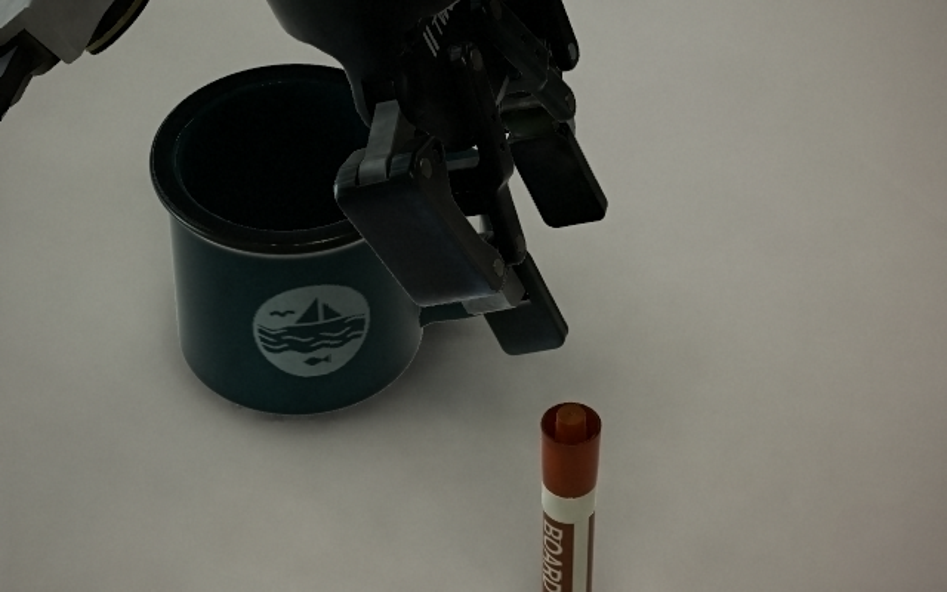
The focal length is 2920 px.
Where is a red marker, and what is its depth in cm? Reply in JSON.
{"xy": [570, 563], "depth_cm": 97.2}
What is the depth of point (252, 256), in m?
1.053
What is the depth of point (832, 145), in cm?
122.3
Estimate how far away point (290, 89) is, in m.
1.111
